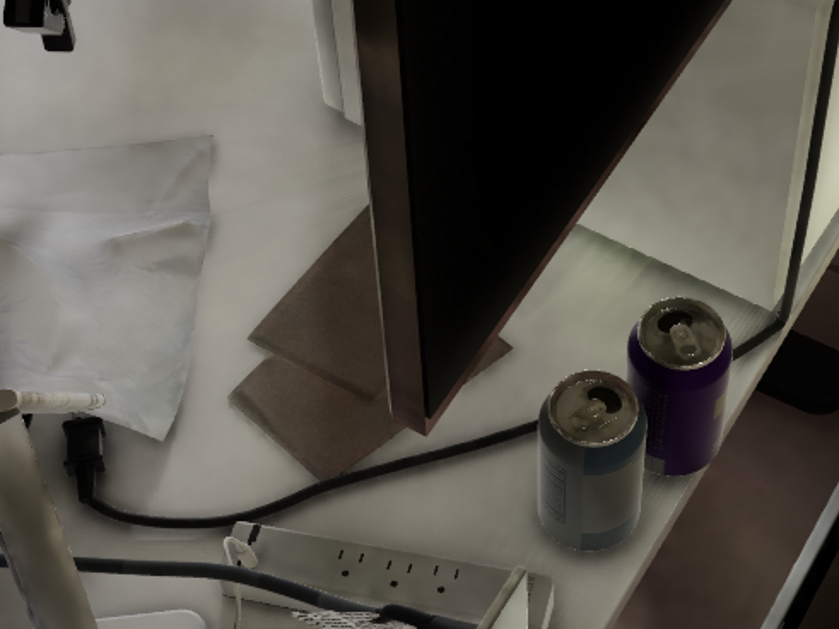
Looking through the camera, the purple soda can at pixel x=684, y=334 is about 124 cm away.
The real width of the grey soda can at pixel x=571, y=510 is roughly 6 cm.
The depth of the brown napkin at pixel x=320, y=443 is 132 cm.
